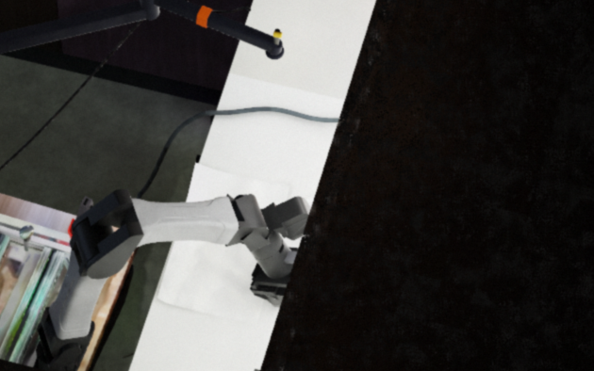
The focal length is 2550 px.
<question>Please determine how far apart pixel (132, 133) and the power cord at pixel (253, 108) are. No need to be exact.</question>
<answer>1.0 meters.</answer>
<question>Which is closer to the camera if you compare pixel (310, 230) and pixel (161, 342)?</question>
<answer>Pixel (310, 230).</answer>
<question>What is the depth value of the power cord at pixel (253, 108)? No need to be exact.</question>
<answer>4.6 meters.</answer>
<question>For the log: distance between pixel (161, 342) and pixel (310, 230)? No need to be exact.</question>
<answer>1.7 meters.</answer>
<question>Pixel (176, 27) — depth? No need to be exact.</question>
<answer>5.3 meters.</answer>
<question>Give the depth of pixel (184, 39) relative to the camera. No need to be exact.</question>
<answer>5.4 meters.</answer>
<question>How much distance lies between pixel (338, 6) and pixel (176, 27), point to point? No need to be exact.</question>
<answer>0.7 meters.</answer>
